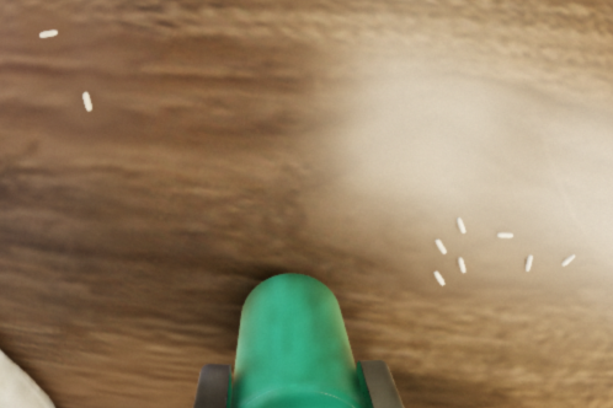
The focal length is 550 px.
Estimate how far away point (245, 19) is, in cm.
13.9
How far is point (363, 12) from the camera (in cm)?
13.9
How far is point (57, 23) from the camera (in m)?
0.139
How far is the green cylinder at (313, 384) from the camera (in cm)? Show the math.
Physical size ≈ 2.6 cm
Edge pixels: (232, 384), (359, 384)
Size in pixels = 359 - 232 = 127 px
Depth = focal length × physical size / size in pixels = 550 × 2.6 / 127 = 11.3 cm
